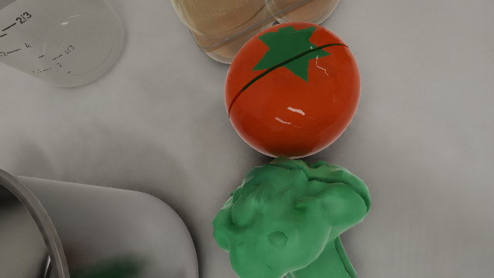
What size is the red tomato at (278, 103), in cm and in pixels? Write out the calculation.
True span ≈ 5.5 cm
Edges: (243, 139), (342, 40)
Span in pixels = √((342 − 243)² + (139 − 40)²) = 140 px
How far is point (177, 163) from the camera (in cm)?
12.0
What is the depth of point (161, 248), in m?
0.078
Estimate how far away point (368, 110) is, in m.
0.114
